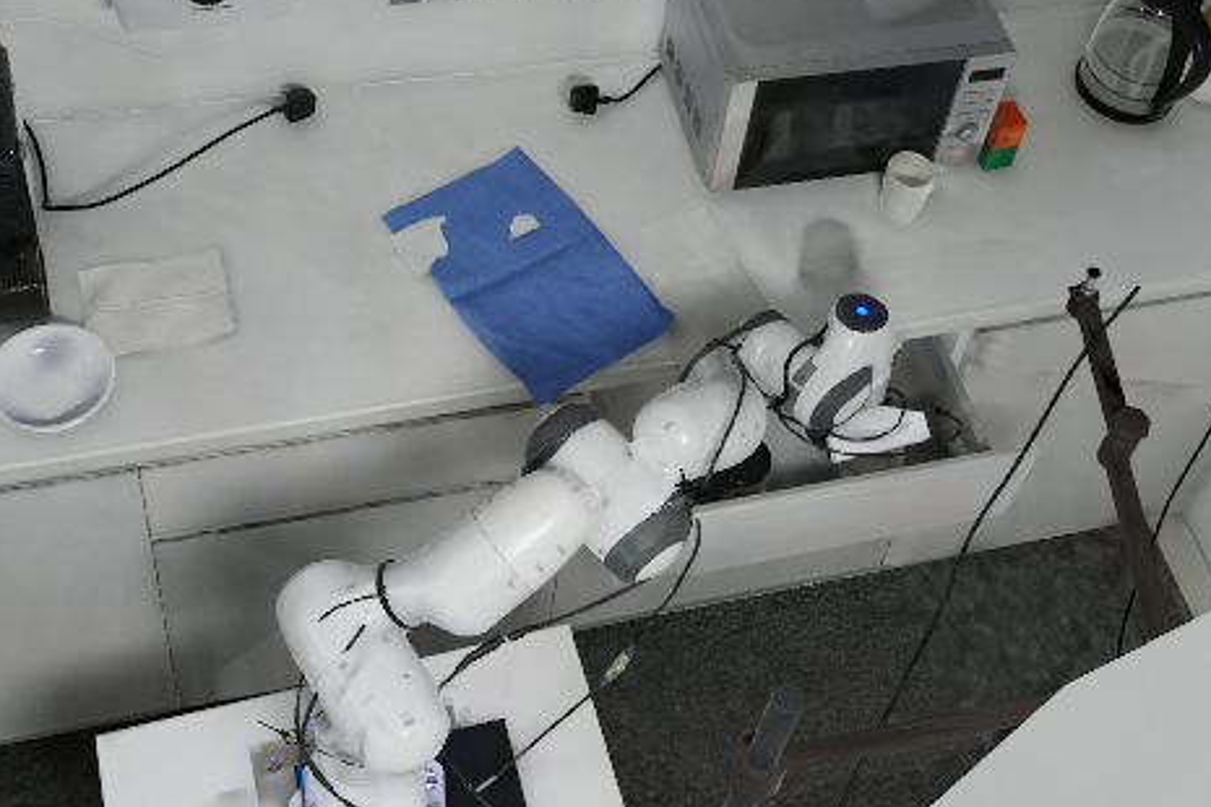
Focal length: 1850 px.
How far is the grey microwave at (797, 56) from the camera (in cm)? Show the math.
True size ≈ 51.5 cm
Opposite edges: (664, 71), (1007, 33)
Size in the image = √((1007 - 664)² + (71 - 33)²) = 345 px
Depth = focal length · true size / size in the image = 1850 · 51.5 / 345 = 276.2 cm
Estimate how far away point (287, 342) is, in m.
2.490
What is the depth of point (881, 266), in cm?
270.8
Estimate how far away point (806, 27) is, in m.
2.644
